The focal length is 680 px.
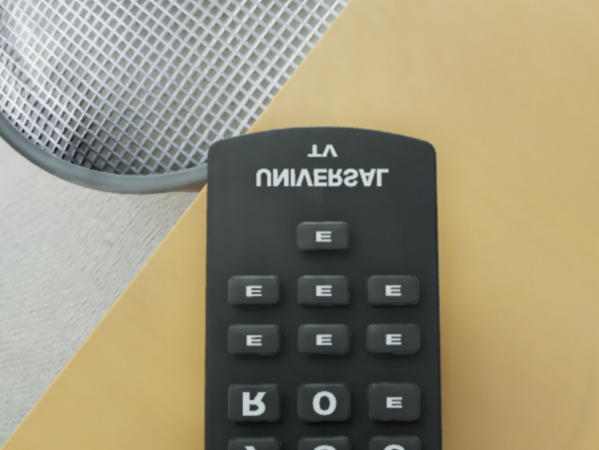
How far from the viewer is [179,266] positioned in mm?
190

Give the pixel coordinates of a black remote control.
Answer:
[360,334]

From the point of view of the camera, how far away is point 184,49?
480mm

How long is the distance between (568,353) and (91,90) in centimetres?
40.9

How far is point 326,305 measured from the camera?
0.454ft

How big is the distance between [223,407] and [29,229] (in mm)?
915

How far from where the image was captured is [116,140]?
49.6cm

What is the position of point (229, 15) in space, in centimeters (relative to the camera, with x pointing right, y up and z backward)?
(-4.8, 14.4, -46.9)

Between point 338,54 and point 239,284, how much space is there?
0.082 meters

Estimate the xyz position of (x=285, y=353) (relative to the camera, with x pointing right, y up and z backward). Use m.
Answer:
(-0.003, -0.026, -0.138)

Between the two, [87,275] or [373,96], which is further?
[87,275]

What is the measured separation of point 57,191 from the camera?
97.1cm

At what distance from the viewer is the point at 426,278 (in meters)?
0.139

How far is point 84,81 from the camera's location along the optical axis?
502 mm

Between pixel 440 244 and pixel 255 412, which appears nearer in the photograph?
pixel 255 412

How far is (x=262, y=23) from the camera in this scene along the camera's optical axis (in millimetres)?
462

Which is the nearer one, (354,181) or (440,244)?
(354,181)

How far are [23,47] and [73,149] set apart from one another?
0.090 metres
